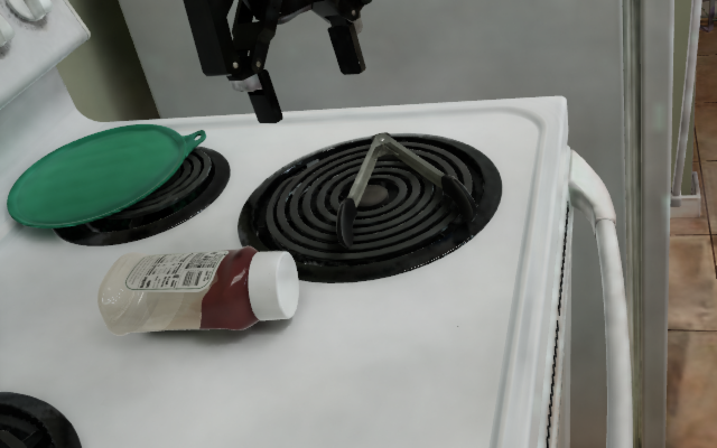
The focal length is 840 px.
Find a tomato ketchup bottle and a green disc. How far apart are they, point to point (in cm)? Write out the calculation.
Tomato ketchup bottle: at (158, 299), depth ≈ 63.4 cm
Green disc: at (115, 174), depth ≈ 88.2 cm
Offset in the image plane ≈ 15.1 cm
Depth offset = 88.2 − 63.4 = 24.8 cm
Distance = √(offset in the image plane² + depth offset²) = √(15.1² + 24.8²) = 29.0 cm
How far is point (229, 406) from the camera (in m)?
0.589
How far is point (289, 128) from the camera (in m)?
0.935
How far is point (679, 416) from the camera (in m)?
1.598
